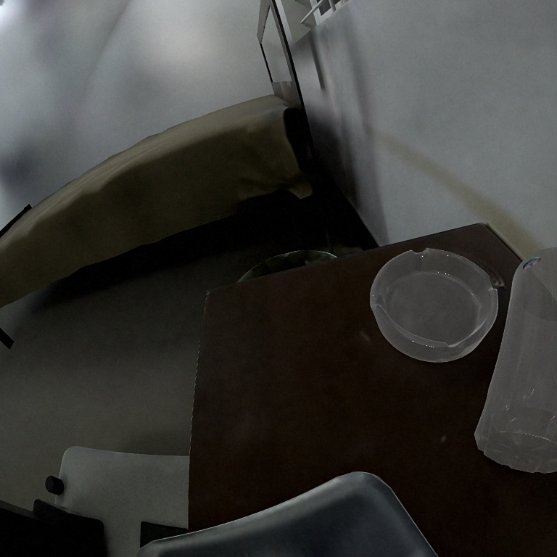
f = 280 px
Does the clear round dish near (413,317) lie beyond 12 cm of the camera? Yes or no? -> Yes.
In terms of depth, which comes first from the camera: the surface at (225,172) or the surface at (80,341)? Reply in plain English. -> The surface at (225,172), I think.
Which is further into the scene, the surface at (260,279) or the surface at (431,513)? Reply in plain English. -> The surface at (260,279), it's more distant.
